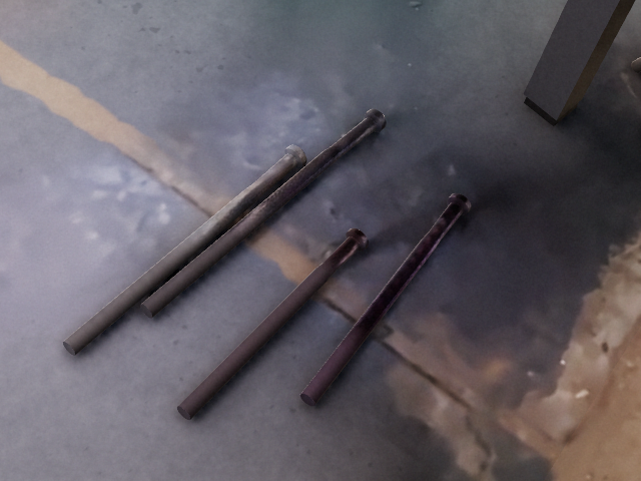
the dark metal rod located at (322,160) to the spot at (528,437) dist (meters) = 0.300
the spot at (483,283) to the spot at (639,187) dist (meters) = 0.202
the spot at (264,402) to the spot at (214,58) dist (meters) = 0.358
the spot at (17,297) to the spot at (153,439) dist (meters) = 0.165
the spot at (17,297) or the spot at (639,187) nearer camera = spot at (17,297)
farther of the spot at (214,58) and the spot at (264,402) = spot at (214,58)
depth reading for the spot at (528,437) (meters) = 0.946
